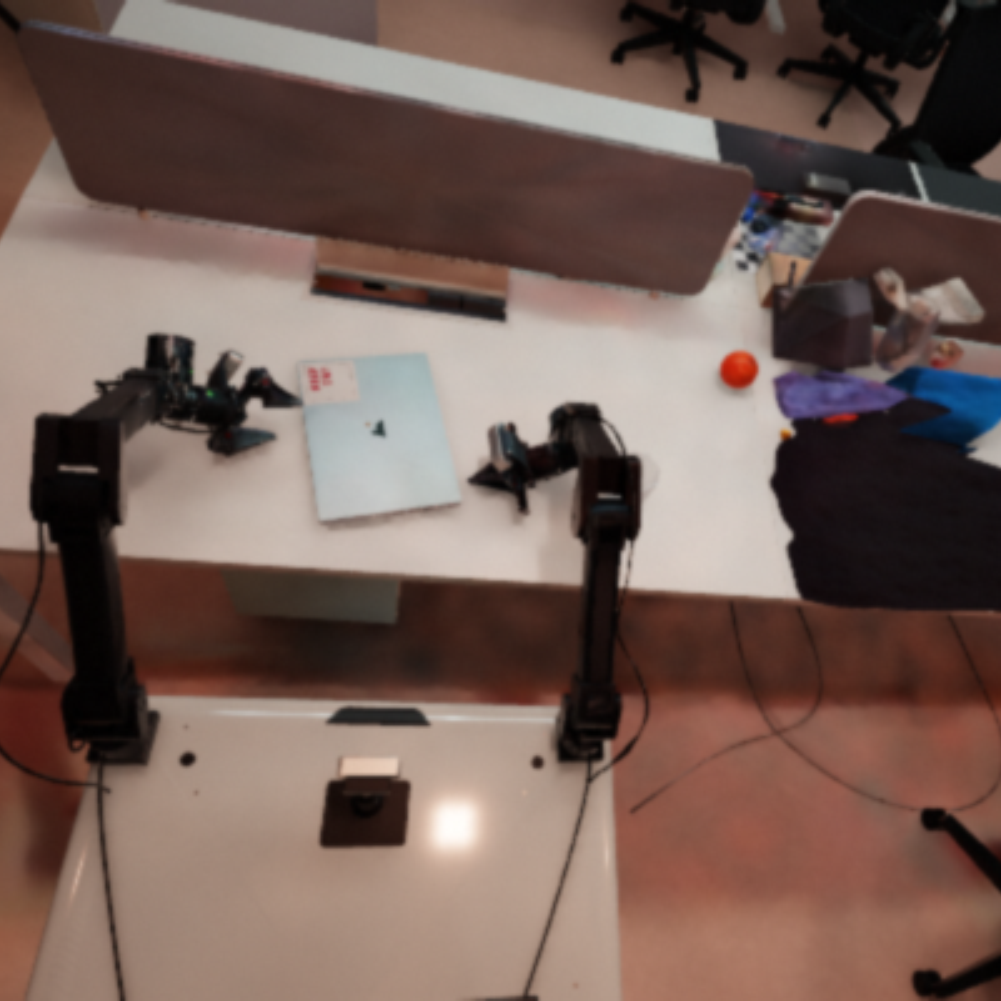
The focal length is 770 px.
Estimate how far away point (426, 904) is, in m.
1.008
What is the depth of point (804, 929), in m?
1.819
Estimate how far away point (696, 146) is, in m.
2.008
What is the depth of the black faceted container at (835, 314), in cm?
154.7
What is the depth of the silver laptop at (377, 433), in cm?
126.6
